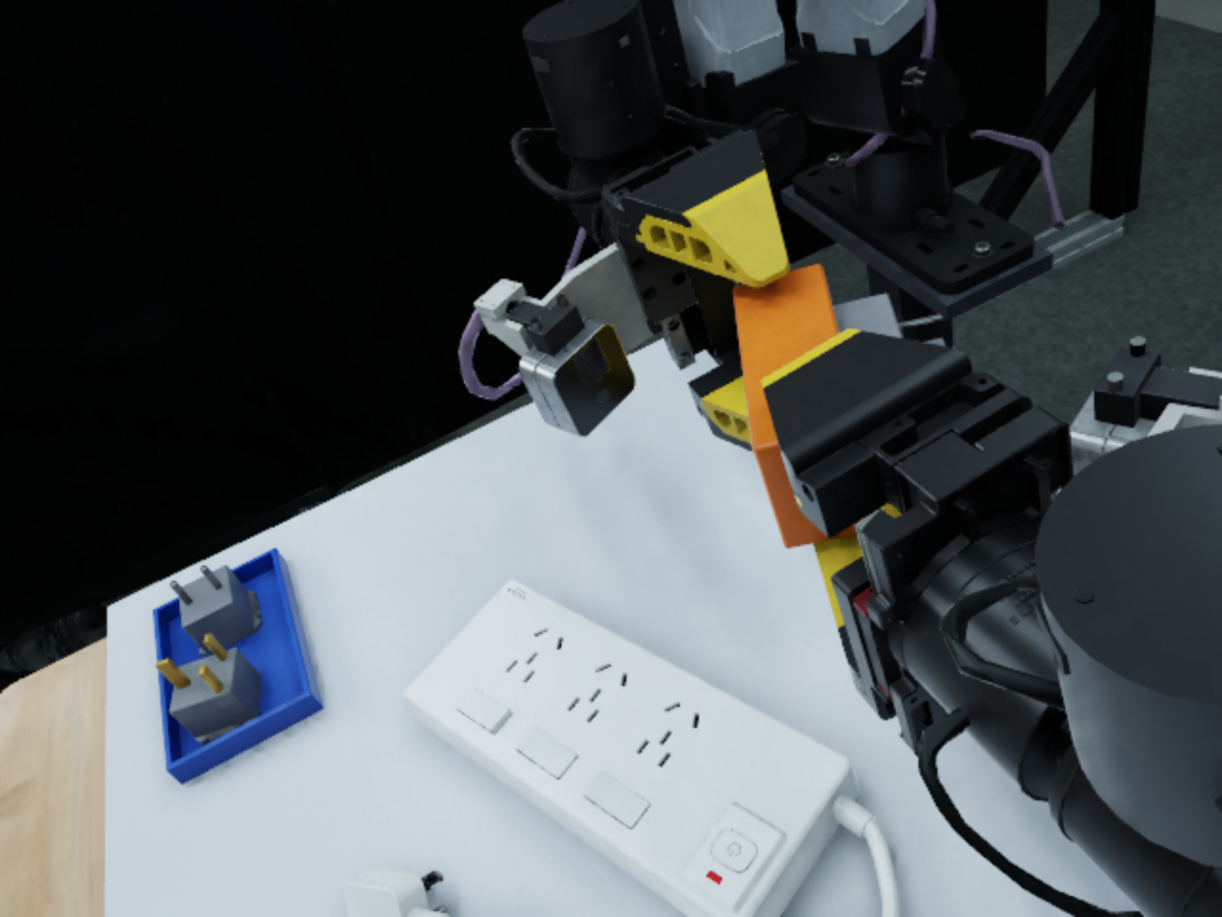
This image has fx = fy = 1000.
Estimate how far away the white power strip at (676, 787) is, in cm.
47.4
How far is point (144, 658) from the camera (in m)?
0.622
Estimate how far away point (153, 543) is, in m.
1.540
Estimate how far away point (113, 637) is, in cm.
64.4
